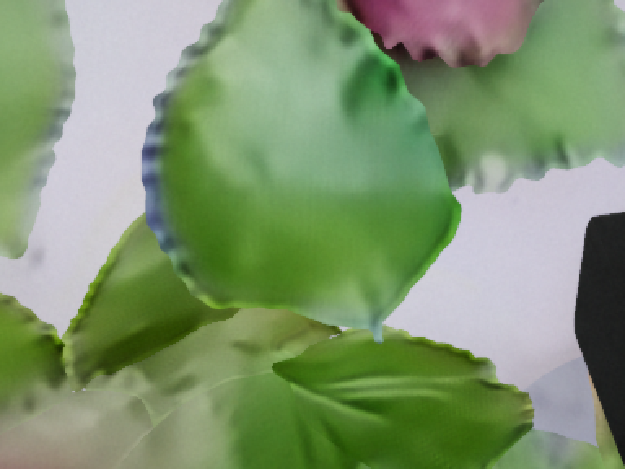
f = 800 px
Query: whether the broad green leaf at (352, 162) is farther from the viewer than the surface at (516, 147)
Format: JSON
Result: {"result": false}
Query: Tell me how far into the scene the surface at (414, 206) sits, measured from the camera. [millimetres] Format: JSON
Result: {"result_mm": 158}
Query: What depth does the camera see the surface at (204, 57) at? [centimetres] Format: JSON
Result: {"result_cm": 15.4}
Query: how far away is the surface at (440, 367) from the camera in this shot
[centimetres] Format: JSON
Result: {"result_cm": 18.5}
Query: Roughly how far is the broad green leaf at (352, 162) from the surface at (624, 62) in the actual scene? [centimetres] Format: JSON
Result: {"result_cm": 6.6}
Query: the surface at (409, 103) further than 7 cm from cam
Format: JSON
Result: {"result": true}
